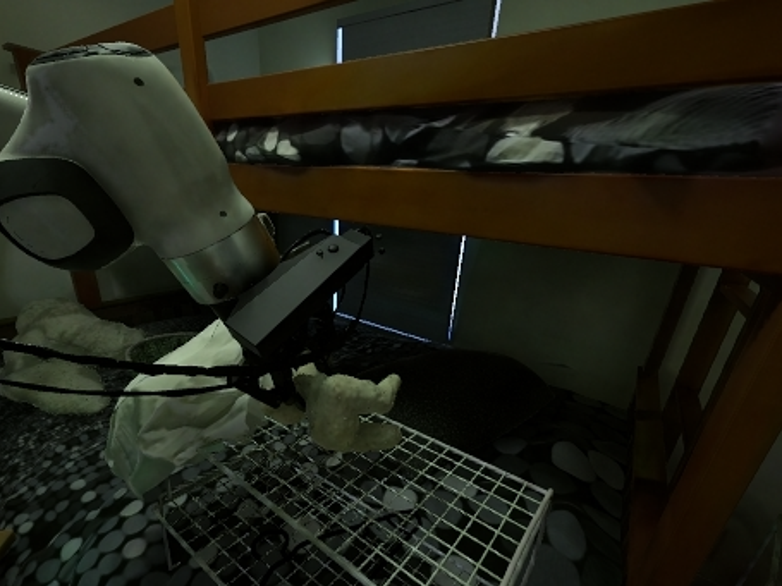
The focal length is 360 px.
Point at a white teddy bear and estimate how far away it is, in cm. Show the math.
Location: (342, 404)
Edges: (326, 449), (337, 374)
Apparent span = sqrt((337 - 326)^2 + (449 - 374)^2) = 76 px
True span ≈ 8.3 cm
Depth = focal length * true span / apparent span = 360 * 8.3 / 76 = 39.3 cm
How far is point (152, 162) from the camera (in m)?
0.240
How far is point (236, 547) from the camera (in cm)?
73.4
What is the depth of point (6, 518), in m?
0.799
